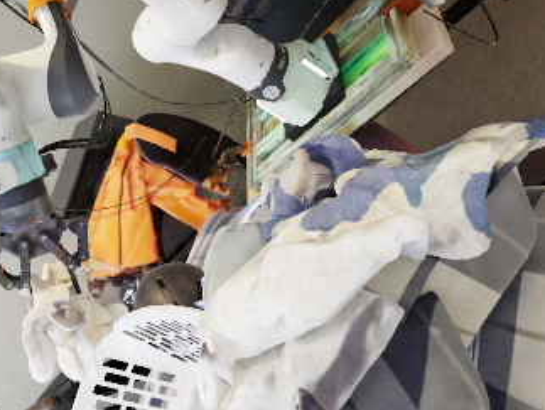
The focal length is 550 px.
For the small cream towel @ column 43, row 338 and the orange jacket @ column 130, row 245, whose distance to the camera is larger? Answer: orange jacket
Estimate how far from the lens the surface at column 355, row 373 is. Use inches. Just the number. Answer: 22.0
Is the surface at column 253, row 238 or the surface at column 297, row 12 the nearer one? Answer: surface at column 253, row 238
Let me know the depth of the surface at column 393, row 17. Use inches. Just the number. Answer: 42.5
